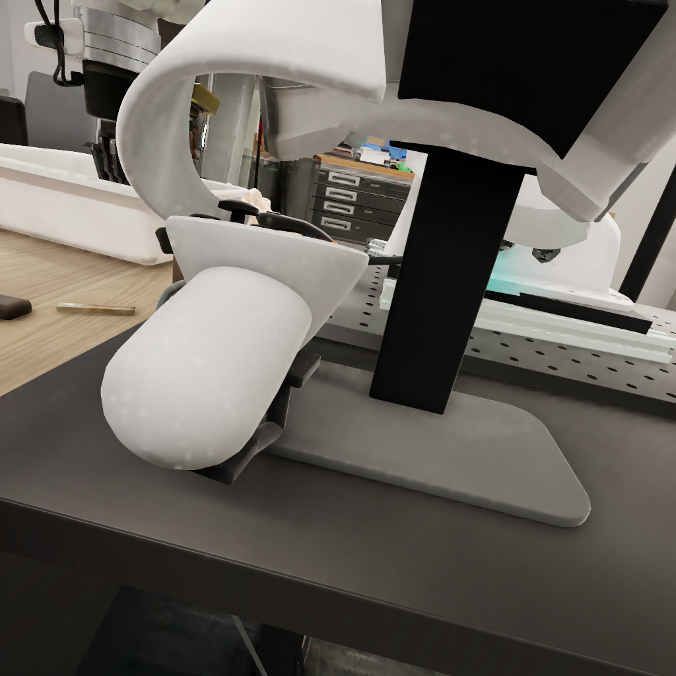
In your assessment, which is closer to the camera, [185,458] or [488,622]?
[185,458]

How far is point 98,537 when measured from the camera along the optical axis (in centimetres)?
11.1

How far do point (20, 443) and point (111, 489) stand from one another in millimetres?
40

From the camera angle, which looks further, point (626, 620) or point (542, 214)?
point (542, 214)

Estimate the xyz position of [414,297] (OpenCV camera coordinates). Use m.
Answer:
(0.033, -0.018, 0.172)

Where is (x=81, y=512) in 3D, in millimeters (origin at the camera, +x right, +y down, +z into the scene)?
(-73, 50, 113)

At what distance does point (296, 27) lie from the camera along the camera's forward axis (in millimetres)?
85

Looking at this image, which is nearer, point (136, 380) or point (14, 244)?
point (136, 380)

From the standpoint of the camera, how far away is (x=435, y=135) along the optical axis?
0.461 feet

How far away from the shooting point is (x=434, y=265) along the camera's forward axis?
0.544 ft

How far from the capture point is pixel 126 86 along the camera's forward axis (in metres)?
0.452

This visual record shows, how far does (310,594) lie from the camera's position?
0.107 meters

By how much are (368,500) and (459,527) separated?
0.032 meters

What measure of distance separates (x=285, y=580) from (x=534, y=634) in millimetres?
68

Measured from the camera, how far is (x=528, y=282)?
31.8 cm

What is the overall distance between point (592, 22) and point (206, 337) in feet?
0.421

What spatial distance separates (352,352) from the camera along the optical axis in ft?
0.824

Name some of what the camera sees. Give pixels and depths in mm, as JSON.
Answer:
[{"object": "stand", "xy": [327, 405], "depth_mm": 179}, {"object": "small bar", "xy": [119, 310], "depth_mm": 356}, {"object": "white rounded cylinder", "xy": [210, 344], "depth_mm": 82}]
